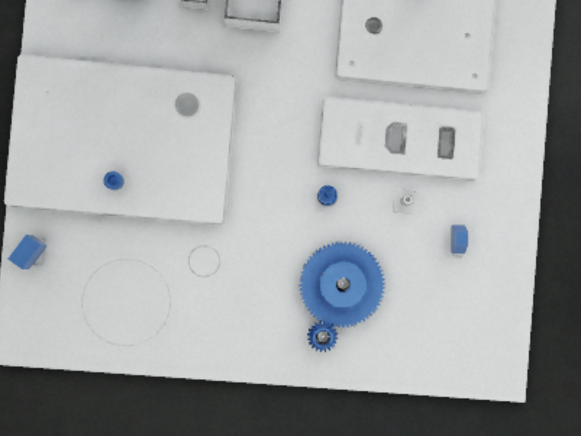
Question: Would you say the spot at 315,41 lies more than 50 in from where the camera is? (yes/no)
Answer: no

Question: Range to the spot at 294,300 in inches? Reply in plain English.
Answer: 24.7 in or so.

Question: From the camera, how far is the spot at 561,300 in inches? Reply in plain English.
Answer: It's 24.9 in away.

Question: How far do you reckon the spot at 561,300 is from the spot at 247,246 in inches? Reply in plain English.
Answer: The distance is about 9.4 in.

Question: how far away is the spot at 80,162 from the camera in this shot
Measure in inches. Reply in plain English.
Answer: 24.4 in, roughly.

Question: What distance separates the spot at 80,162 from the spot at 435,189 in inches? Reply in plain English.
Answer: Straight line: 10.0 in.

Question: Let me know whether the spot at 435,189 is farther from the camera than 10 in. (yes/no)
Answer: yes

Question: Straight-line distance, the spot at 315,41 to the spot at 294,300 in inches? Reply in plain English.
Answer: I get 7.5 in.

